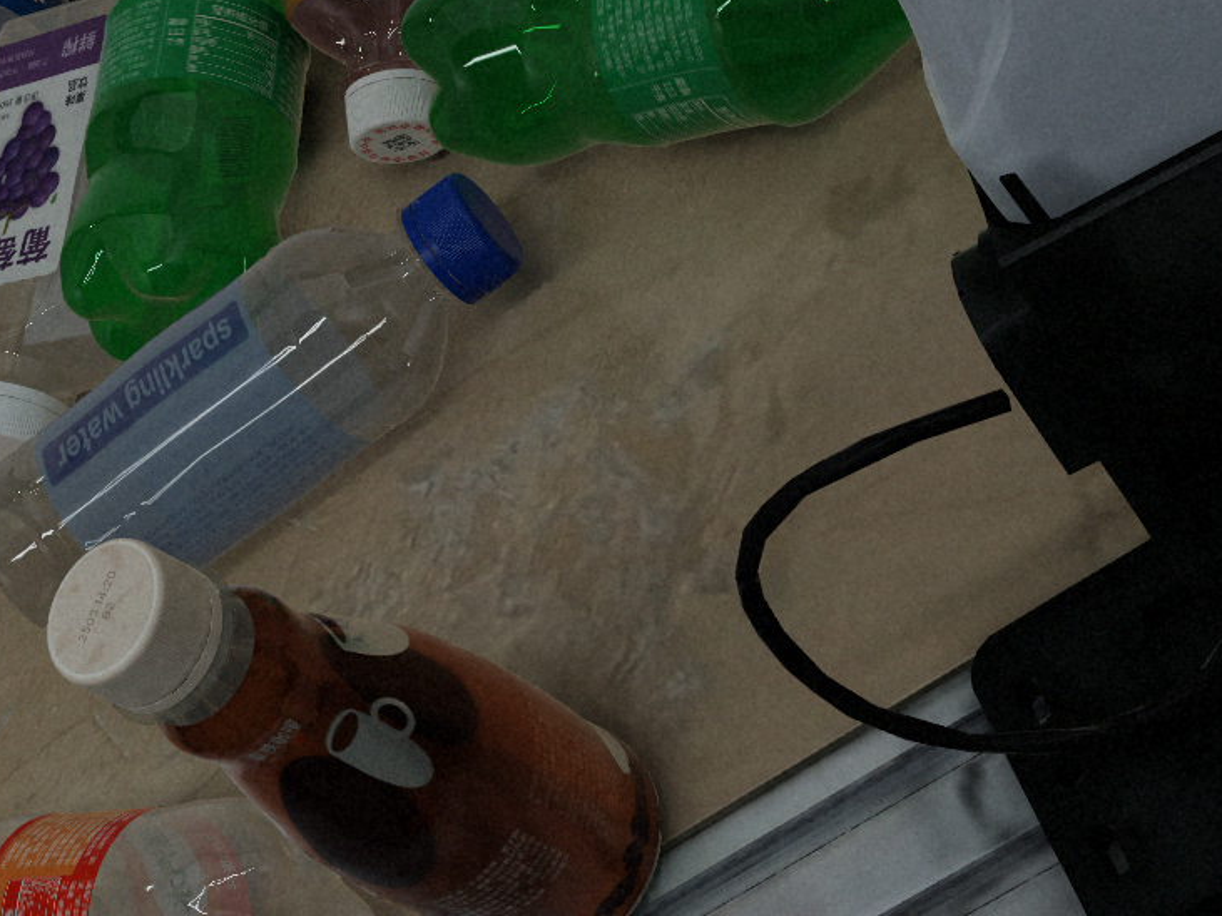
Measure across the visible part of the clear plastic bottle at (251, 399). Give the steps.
Actual size ≈ 15.0 cm
Endpoints: (1, 590), (437, 258)
Size in pixels = √((437 − 1)² + (590 − 258)²) = 548 px
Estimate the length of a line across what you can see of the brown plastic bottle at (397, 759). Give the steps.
Actual size ≈ 5.4 cm
Endpoints: (339, 875), (456, 645)
Size in pixels = √((456 − 339)² + (875 − 645)²) = 258 px
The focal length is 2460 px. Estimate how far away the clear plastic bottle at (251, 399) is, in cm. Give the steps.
Depth = focal length × actual size ÷ size in pixels = 2460 × 15.0 ÷ 548 = 67.3 cm
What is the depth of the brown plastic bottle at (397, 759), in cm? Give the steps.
Depth = focal length × actual size ÷ size in pixels = 2460 × 5.4 ÷ 258 = 51.5 cm
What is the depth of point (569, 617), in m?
0.61
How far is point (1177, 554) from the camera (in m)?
0.41
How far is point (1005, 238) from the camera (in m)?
0.38
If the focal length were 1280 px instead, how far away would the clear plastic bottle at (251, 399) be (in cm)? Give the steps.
Depth = focal length × actual size ÷ size in pixels = 1280 × 15.0 ÷ 548 = 35.0 cm
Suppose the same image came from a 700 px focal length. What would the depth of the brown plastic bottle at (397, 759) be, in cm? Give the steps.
Depth = focal length × actual size ÷ size in pixels = 700 × 5.4 ÷ 258 = 14.7 cm
